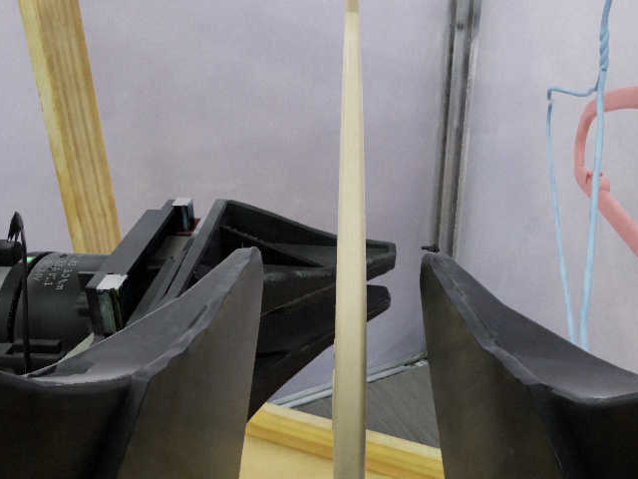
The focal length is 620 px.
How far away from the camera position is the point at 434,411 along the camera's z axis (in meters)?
0.805

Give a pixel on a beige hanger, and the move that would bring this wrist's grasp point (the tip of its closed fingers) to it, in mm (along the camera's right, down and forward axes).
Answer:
(350, 430), offset (1, 38, -20)

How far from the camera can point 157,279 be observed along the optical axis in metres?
0.210

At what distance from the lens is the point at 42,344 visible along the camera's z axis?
0.694 feet

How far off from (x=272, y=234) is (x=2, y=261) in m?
0.106

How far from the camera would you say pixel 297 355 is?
24.7cm

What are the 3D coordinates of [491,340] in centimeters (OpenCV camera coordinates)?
(2.6, 1.5, 9.4)

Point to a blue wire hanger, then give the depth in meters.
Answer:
[588, 268], 0.279 meters

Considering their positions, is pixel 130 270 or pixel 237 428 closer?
pixel 237 428

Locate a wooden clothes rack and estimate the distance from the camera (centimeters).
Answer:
(92, 180), 54.6 centimeters

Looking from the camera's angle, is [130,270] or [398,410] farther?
[398,410]

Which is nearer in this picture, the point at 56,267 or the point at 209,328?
the point at 209,328

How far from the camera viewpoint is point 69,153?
0.516 metres

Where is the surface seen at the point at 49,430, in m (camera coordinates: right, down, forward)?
(-0.023, 0.017, 0.054)

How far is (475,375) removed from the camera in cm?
9.7

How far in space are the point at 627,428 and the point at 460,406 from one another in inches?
2.35

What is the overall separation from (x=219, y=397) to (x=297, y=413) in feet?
2.129

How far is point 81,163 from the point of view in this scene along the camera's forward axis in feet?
1.740

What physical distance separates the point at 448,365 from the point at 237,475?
0.163ft

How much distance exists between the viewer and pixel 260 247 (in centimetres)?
25.2
